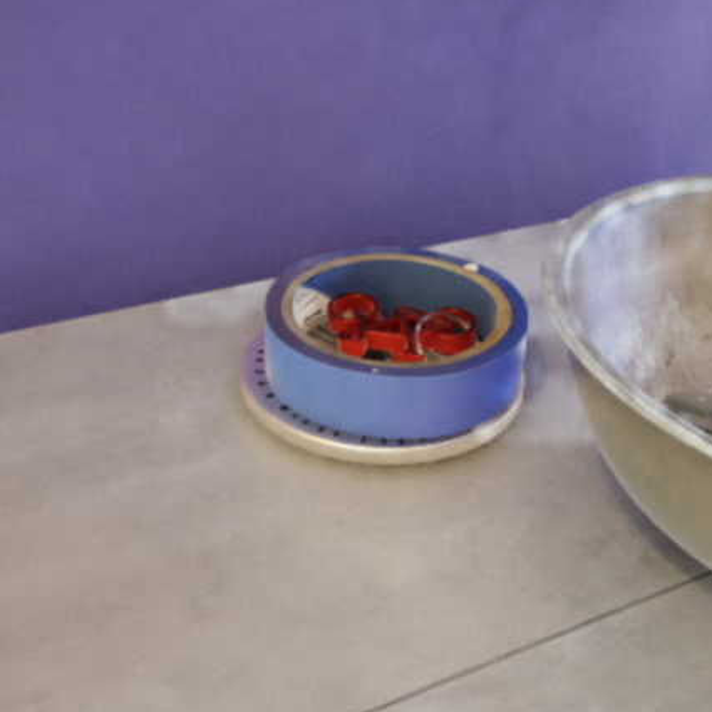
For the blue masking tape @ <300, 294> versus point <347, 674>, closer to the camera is point <347, 674>.
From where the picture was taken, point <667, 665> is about 280 millimetres away.
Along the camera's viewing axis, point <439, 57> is 482 millimetres out.
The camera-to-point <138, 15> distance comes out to 407 millimetres.
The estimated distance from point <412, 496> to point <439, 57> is 233 millimetres.
